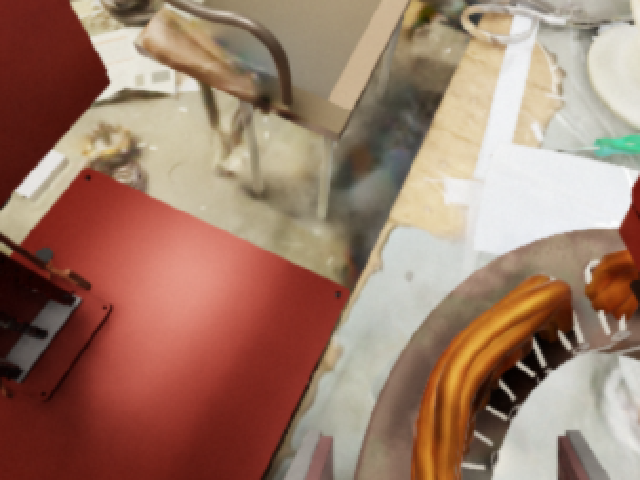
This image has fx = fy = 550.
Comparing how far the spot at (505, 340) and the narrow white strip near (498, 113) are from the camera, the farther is the narrow white strip near (498, 113).
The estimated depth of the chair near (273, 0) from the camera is 95.9 cm.
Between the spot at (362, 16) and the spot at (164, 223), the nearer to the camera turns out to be the spot at (362, 16).
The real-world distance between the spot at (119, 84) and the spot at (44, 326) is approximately 71.4 cm.
